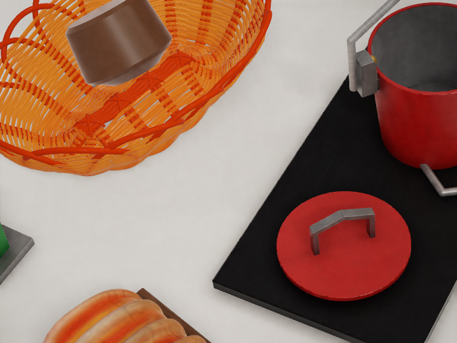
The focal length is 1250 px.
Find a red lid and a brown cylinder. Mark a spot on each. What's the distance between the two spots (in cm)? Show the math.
Red lid: at (335, 249), depth ≈ 61.3 cm
Brown cylinder: at (135, 43), depth ≈ 67.5 cm
Offset in the image plane ≈ 14.9 cm
Depth offset = 67.5 − 61.3 = 6.2 cm
Straight-line distance = √(offset in the image plane² + depth offset²) = √(14.9² + 6.2²) = 16.1 cm
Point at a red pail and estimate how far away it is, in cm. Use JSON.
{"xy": [425, 110], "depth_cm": 60.8}
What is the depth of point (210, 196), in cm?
66.2
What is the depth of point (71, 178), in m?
0.680
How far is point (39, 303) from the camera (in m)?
0.628
